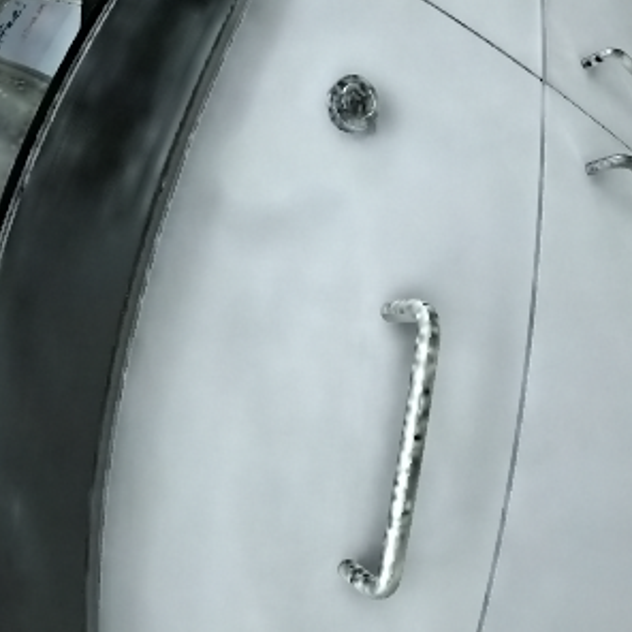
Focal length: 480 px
deeper of the spot at pixel (530, 86) and the white cabinet panel near (393, 285) ... The spot at pixel (530, 86).
the cabinet door near (560, 609) / the white cabinet panel near (393, 285) distance ... 8.7 inches.
real distance the spot at pixel (201, 496) to the spot at pixel (586, 353) ... 7.9 inches.
